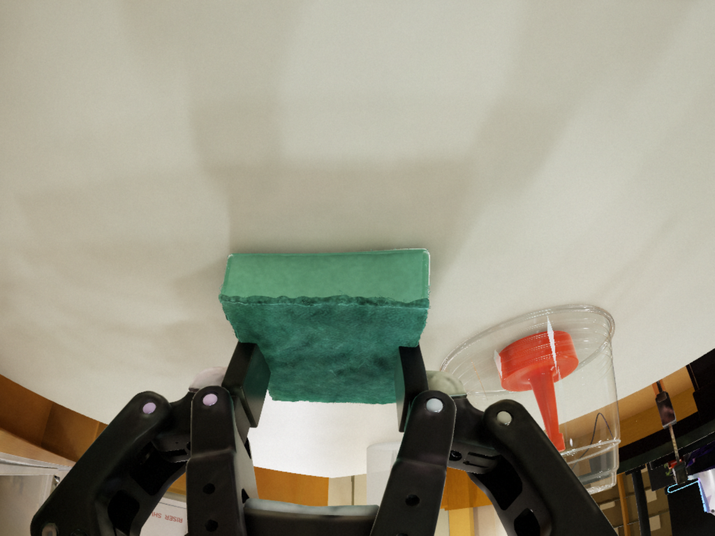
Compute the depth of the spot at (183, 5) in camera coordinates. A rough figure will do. 2 inches
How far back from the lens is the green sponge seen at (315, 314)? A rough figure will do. 4 inches
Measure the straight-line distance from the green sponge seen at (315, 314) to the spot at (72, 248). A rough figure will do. 4 inches
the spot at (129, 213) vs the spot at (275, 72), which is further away the spot at (129, 213)
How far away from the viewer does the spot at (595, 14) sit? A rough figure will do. 2 inches
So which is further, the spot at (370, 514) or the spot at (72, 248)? the spot at (72, 248)
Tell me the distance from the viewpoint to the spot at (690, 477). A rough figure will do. 13 inches
